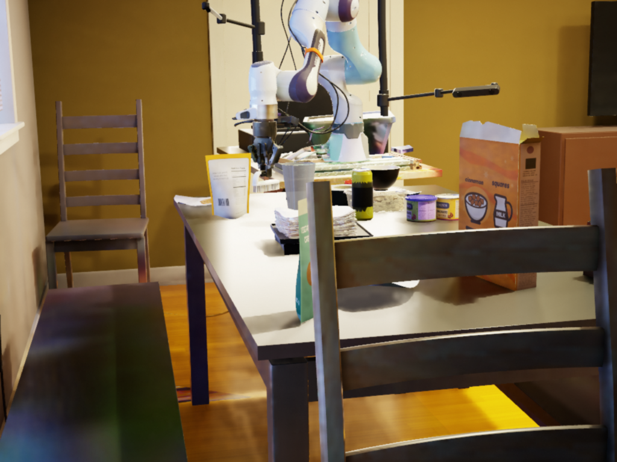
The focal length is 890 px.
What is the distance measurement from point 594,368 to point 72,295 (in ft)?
6.268

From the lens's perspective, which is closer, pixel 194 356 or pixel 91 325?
pixel 91 325

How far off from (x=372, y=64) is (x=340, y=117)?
22.5 cm

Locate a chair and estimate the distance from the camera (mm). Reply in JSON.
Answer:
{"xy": [598, 441], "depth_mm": 1172}

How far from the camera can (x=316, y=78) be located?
2805 millimetres

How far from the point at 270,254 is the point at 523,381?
758 millimetres

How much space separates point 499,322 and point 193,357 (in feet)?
5.846

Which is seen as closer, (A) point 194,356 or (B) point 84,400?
(B) point 84,400

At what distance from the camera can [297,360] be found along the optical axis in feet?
4.798

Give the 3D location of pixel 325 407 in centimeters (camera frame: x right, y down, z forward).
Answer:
(2.0, 21.4, 108.0)

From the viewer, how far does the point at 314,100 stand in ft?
13.215

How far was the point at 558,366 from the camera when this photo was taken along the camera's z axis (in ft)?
3.841

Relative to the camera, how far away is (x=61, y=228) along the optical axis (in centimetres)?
413.1

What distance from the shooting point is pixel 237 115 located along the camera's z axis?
276.6 cm

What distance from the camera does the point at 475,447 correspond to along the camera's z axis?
115.5cm

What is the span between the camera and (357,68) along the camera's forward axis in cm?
322.9

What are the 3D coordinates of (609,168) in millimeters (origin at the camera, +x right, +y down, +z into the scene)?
(389, -81, 1156)

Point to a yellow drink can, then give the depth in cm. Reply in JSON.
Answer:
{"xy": [358, 183], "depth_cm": 252.4}

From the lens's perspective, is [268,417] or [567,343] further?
[268,417]

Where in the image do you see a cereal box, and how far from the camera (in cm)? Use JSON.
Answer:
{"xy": [484, 171], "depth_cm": 178.6}
